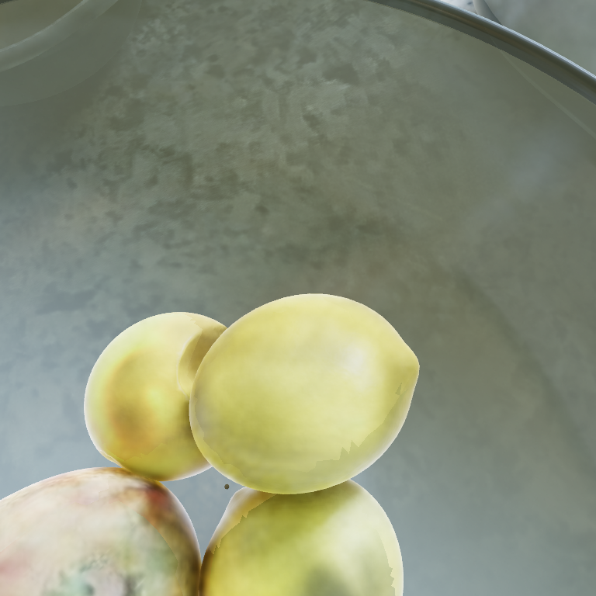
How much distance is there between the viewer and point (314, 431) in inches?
3.60

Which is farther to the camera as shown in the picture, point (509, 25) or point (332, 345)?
point (509, 25)

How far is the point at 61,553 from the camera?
0.311ft

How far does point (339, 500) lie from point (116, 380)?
0.07 m

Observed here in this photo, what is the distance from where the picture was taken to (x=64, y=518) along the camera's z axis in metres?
0.10

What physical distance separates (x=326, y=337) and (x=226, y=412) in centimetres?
3.2

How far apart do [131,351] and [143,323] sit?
0.043ft

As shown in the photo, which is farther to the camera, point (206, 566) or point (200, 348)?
point (200, 348)

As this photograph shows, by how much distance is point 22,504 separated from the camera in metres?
0.10

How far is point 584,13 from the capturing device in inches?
6.19

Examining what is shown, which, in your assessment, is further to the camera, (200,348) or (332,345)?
(200,348)

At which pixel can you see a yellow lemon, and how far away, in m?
(332, 383), 0.095 m

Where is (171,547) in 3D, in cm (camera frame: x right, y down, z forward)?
(-3.5, 6.9, 10.8)

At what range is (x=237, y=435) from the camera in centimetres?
9.3

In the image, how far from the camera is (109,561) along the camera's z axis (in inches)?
3.90

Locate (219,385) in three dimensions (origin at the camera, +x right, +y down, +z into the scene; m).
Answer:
(-0.020, 0.022, 0.099)

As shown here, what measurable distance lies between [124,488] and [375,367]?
8.0 cm

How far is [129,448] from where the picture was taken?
11.7cm
